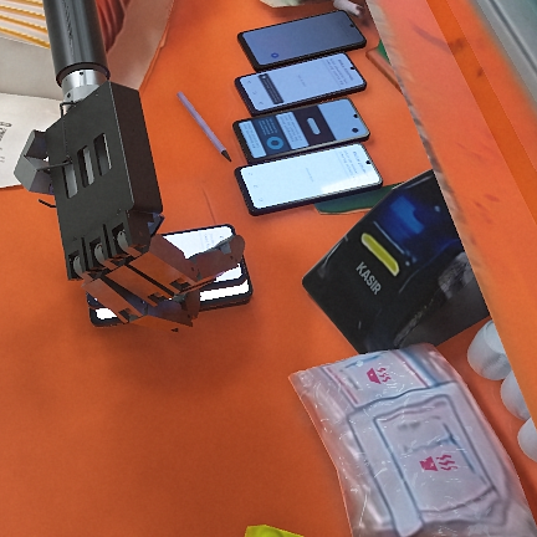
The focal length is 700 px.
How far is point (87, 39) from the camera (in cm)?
64.3
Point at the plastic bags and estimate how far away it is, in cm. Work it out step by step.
Pixel: (412, 466)
Edges: (340, 485), (490, 425)
Apparent size = sqrt((490 - 340)^2 + (485 - 425)^2) = 162 px
True size ≈ 15.0 cm
Distance from the camera = focal length * true size / apparent size = 700 * 15.0 / 162 = 64.8 cm
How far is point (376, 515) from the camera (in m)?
0.579
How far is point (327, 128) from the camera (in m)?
0.890
